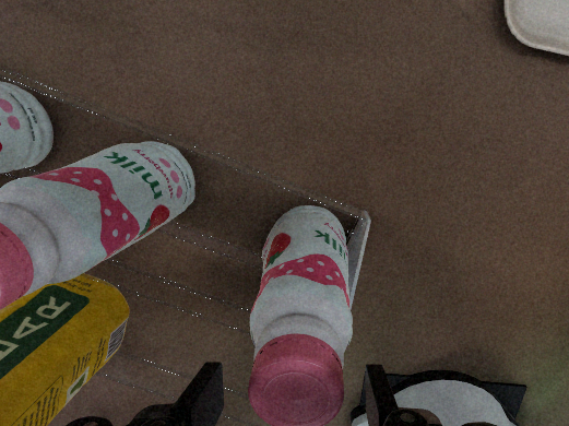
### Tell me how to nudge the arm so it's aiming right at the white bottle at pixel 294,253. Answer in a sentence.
Adjust 0.5 cm left and 4.7 cm up.

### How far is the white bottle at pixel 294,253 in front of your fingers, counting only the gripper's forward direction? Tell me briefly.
6.6 cm ahead.

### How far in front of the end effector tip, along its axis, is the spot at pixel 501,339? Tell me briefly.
21.2 cm more.

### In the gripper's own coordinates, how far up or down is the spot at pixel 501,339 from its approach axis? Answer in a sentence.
Go 5.9 cm down.

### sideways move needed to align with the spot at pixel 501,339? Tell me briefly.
19.4 cm right, roughly.

